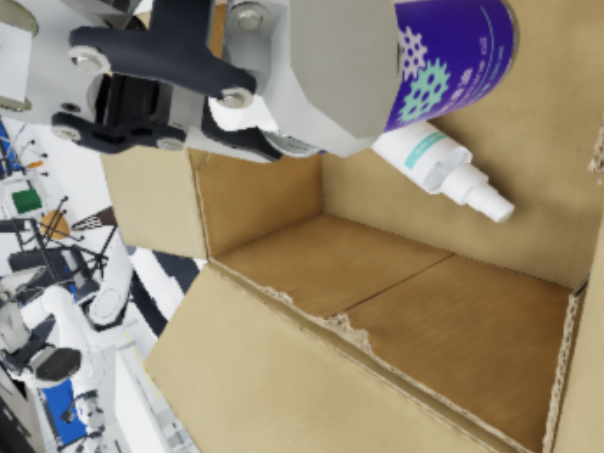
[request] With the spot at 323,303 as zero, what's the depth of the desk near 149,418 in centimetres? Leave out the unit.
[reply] 113.7
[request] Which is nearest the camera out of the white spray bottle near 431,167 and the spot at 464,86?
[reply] spot at 464,86
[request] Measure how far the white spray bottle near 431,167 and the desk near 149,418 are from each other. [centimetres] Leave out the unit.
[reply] 148.7
